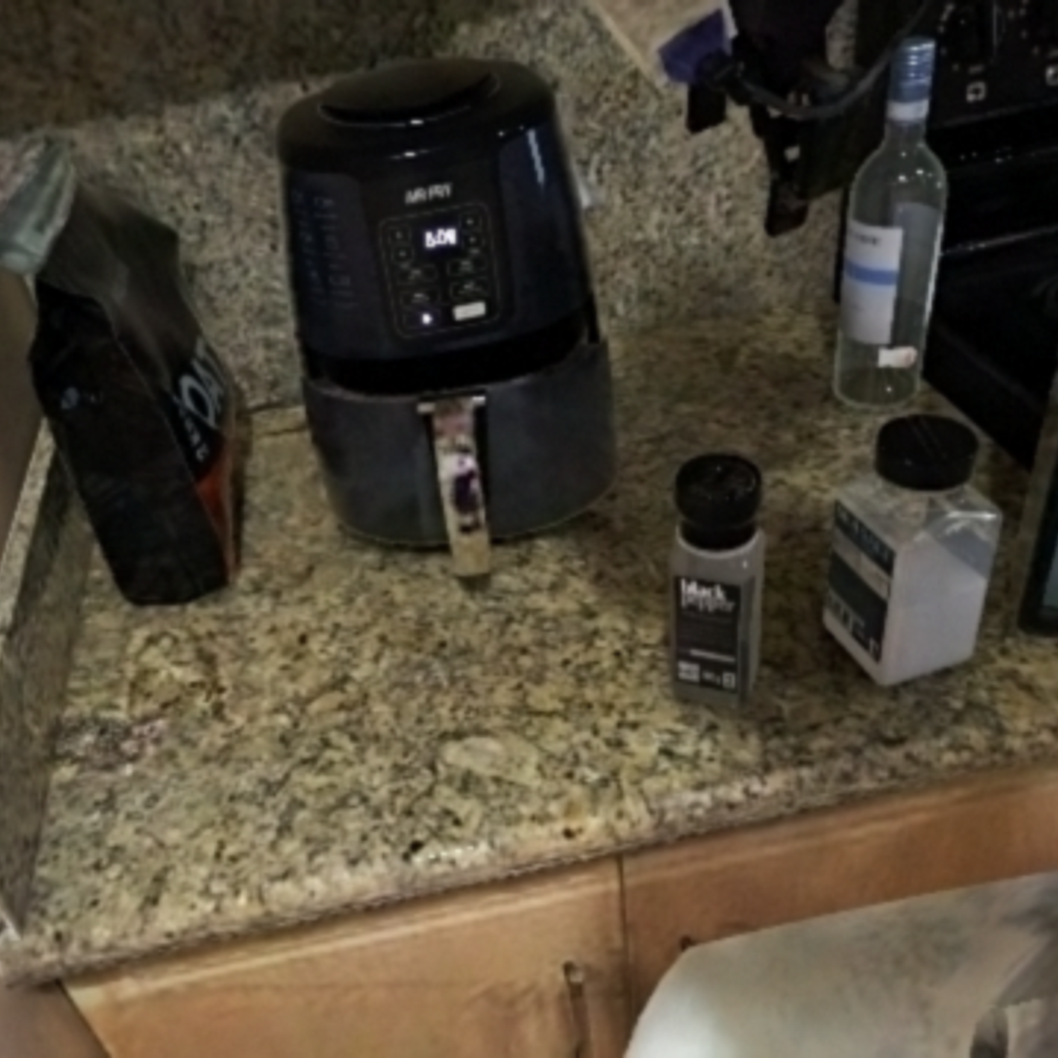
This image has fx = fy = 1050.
**Question:** What's the depth to the spice grinder seen at <703, 650>? Tell me briefly.
**Answer:** Somewhere near 68.6 centimeters.

**Question:** What's the depth to the clear bottle seen at <886, 286>? Tell me briefly.
**Answer:** Somewhere near 88.3 centimeters.

**Question:** What's the depth to the salt container seen at <933, 621>? Tell me briefly.
**Answer:** Somewhere near 67.3 centimeters.

**Question:** What's the depth to the air fryer seen at <407, 224>? Tell me briefly.
**Answer:** Somewhere near 76.8 centimeters.

**Question:** How long is it, the clear bottle seen at <886, 286>? Answer in a sentence.
**Answer:** I'd say 24.2 centimeters.

